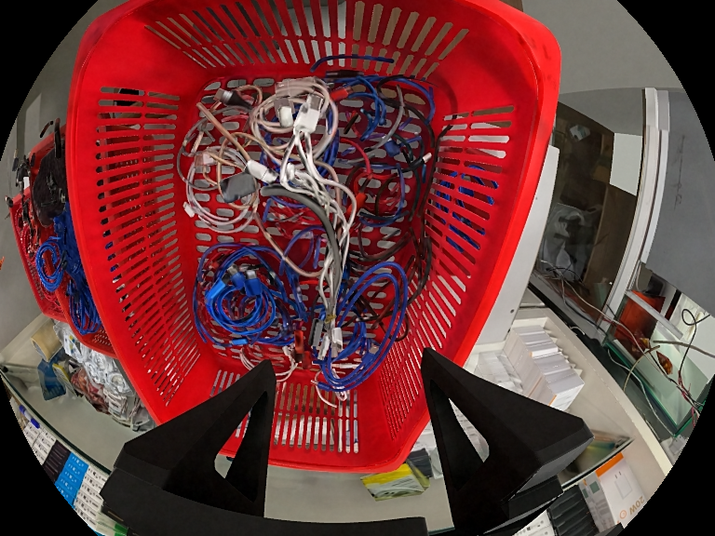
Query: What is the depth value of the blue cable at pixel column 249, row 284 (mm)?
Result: ~181 mm
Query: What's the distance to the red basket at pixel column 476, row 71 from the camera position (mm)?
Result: ~116 mm
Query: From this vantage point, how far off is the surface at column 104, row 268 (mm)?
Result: ~125 mm
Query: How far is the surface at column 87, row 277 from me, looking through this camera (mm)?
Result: ~111 mm
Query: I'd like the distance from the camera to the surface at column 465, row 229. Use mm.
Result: ~155 mm
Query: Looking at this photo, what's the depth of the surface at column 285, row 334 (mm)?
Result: ~281 mm
